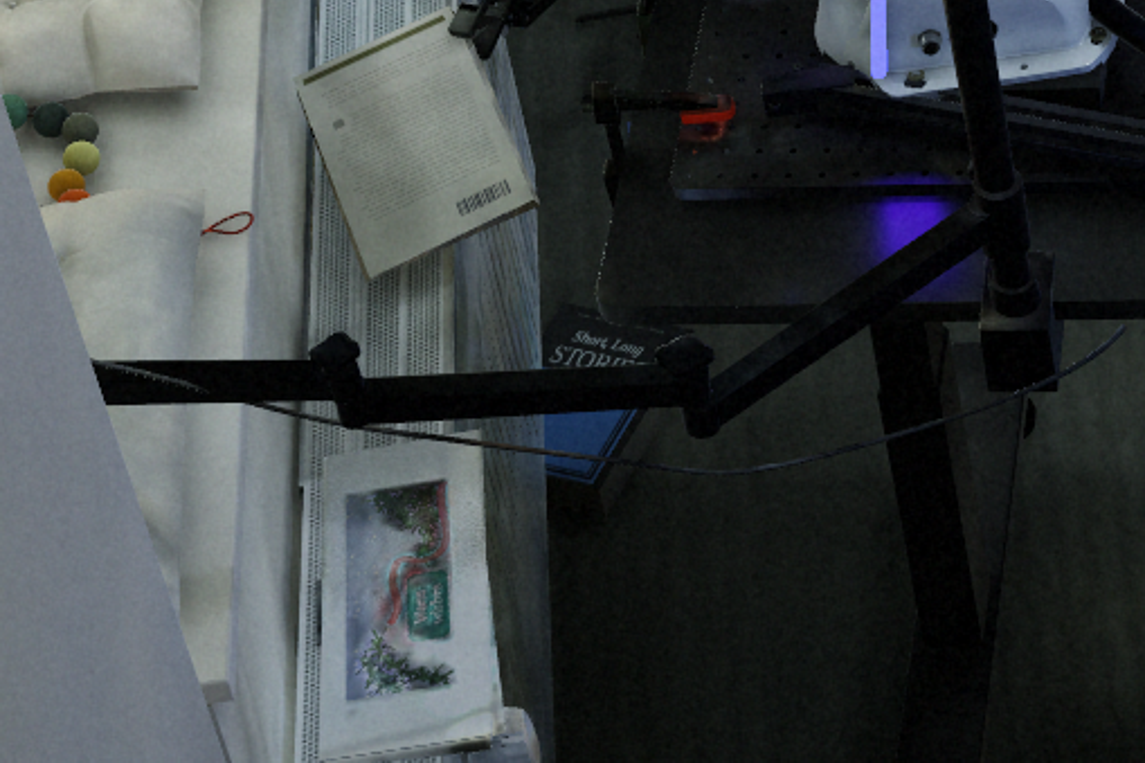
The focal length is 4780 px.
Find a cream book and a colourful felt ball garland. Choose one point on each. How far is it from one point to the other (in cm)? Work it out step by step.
Cream book: pixel (385, 111), depth ~ 373.5 cm
Colourful felt ball garland: pixel (77, 156), depth ~ 352.3 cm
Gap across the image ~ 21.7 cm
Depth gap = 373.5 - 352.3 = 21.2 cm
Total distance = sqrt(gap across the image**2 + depth gap**2) = sqrt(21.7**2 + 21.2**2) = 30.3 cm
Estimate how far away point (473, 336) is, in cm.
377.9
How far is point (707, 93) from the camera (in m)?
3.48
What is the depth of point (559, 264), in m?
4.50
